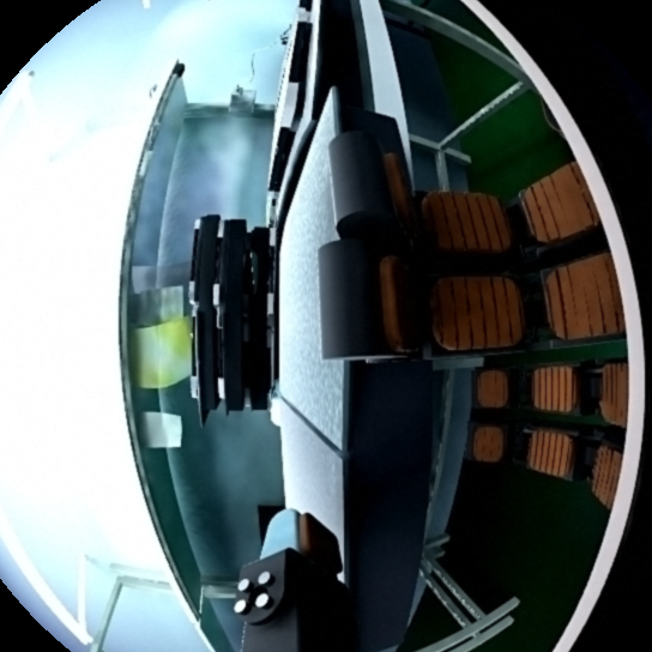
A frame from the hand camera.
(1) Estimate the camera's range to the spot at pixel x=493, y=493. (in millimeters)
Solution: ~791 millimeters.
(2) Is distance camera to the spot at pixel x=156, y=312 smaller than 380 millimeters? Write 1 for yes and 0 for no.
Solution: 0
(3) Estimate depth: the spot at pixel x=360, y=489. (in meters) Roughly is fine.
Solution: ~0.10 meters.
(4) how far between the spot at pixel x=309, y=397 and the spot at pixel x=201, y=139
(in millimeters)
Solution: ~955 millimeters.
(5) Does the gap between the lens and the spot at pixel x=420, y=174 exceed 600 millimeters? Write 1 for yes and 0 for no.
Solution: 1
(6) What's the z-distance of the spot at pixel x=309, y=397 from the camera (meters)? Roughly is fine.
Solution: ~0.16 meters.
